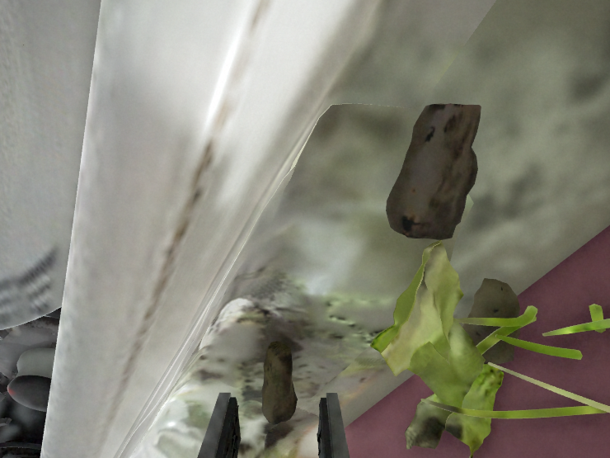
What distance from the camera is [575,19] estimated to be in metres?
0.078

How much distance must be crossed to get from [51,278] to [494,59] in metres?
0.162

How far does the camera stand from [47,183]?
84mm

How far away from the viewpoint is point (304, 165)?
88 mm

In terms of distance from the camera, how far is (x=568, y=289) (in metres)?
0.119

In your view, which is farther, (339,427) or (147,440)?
(147,440)

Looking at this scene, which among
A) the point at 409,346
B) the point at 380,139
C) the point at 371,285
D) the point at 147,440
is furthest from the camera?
the point at 147,440

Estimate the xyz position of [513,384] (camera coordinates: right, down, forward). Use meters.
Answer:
(0.088, 0.066, 0.122)

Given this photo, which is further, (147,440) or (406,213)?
(147,440)

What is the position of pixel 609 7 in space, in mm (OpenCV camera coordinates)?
(82, -59, 77)

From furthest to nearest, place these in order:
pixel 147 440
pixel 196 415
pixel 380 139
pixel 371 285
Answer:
pixel 196 415, pixel 147 440, pixel 371 285, pixel 380 139

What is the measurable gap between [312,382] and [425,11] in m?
0.178

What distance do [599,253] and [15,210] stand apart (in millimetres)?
214

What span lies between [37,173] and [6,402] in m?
0.372

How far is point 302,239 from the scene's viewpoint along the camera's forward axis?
115mm

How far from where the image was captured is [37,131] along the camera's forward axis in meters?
0.077

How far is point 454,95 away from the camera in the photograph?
0.088 metres

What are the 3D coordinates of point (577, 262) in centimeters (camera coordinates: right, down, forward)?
(11.3, 1.4, 11.9)

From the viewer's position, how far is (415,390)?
0.541 ft

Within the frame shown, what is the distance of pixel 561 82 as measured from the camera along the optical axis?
0.087 meters

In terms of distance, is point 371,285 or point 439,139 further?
point 371,285

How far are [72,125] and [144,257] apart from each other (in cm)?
7.2

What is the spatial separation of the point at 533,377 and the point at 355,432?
0.408 feet
